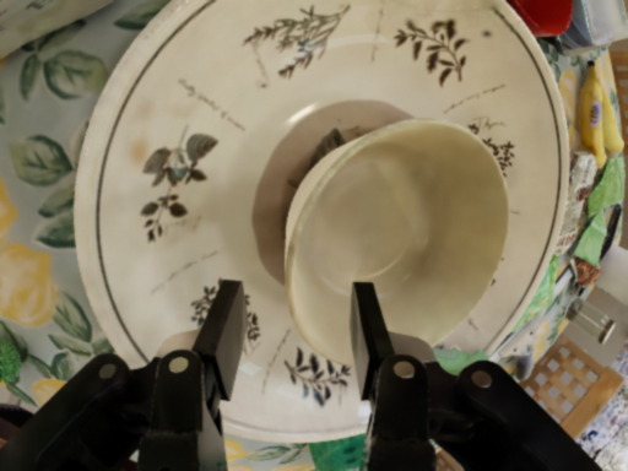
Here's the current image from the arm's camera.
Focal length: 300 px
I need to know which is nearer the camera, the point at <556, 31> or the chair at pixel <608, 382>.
The point at <556, 31>
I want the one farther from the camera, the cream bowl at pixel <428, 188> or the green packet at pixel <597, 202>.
The green packet
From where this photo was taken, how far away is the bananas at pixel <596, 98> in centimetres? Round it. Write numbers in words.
Twenty-three centimetres
